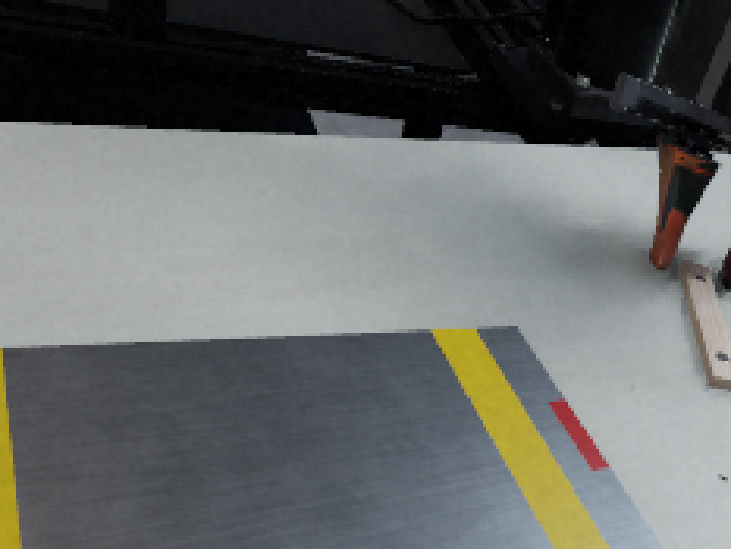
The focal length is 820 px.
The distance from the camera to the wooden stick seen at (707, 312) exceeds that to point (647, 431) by eight centimetres.
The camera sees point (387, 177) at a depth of forty-nine centimetres.
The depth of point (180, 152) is forty-seven centimetres.
